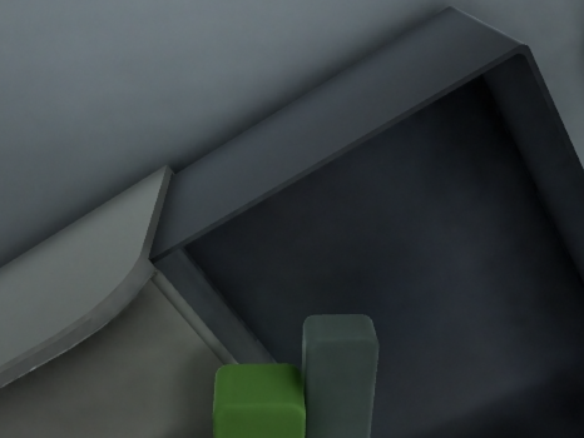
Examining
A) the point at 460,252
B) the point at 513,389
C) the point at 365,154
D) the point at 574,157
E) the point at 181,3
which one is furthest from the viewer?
the point at 513,389

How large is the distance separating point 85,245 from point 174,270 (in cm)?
3.4

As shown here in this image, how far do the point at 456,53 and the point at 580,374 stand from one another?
0.586 feet

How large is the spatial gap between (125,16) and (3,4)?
4.0 centimetres

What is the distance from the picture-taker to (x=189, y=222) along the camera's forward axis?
17.8 cm

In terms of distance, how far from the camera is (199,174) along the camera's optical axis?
20.7 centimetres

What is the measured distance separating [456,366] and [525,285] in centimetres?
4.7

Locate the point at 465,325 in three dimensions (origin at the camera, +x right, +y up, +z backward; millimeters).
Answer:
(72, -45, -263)

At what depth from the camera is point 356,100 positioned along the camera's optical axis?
181mm

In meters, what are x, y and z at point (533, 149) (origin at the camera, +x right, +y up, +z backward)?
(0.078, 0.023, -0.203)

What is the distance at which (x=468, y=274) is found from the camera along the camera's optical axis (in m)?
0.25

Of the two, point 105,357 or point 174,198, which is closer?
point 105,357

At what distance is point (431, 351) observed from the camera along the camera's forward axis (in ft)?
0.88

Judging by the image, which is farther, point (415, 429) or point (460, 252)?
point (415, 429)

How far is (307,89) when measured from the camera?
0.707 feet

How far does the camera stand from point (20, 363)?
0.521 feet

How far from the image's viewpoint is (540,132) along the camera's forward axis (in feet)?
0.59

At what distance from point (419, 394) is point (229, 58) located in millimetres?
170

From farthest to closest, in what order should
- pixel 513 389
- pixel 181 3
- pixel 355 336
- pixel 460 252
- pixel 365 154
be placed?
pixel 513 389, pixel 460 252, pixel 365 154, pixel 181 3, pixel 355 336

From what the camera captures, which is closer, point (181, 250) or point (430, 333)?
point (181, 250)

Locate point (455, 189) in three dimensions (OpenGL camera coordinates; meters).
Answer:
(0.061, 0.011, -0.233)

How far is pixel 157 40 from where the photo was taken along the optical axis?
0.20 metres
